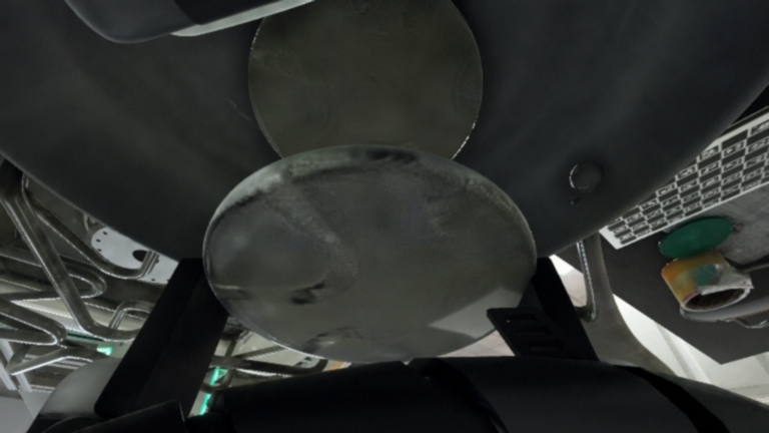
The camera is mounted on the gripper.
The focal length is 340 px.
Check whether the grate at [71, 234] sits less than 5 inches away from the jaw tips. No.
